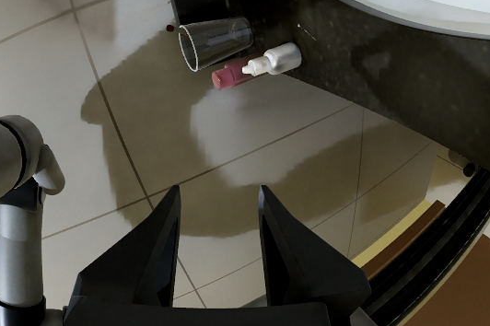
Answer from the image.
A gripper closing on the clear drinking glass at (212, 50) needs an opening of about 5.5 centimeters.
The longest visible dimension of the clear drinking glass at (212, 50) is 10.6 centimeters.
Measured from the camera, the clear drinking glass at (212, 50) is 37.6 centimeters away.
